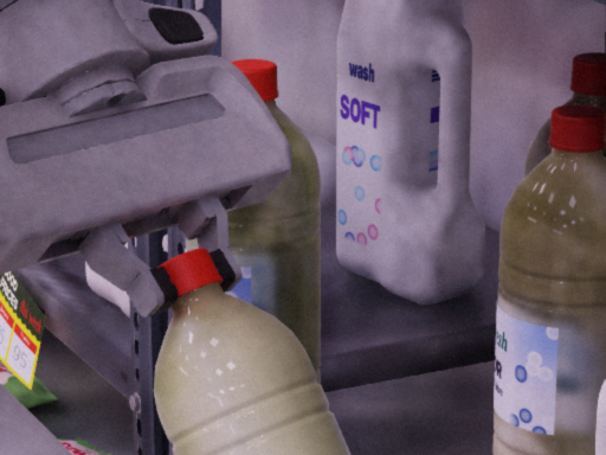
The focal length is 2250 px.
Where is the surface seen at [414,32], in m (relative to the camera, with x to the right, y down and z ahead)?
(0.079, -0.137, 1.590)

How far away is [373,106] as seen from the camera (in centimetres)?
162.9

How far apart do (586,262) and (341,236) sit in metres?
0.514

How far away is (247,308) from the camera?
110.6 cm

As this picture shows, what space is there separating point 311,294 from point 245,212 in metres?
0.071

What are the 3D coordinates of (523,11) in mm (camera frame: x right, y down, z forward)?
(176, -172, 1797)

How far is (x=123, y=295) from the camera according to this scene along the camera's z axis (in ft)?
5.243

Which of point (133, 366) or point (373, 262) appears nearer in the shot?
point (133, 366)

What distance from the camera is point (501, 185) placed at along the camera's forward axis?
1.865 meters

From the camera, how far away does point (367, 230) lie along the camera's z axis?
1.661 m

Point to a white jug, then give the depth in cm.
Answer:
(400,130), 161.9 cm

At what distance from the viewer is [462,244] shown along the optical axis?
5.351 feet

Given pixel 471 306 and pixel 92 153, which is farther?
pixel 471 306

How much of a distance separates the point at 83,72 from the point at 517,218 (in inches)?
9.76

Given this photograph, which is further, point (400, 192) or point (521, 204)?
point (400, 192)

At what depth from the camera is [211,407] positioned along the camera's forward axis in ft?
3.532

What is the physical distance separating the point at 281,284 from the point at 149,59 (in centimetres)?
19.7

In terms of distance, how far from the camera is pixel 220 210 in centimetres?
115.1
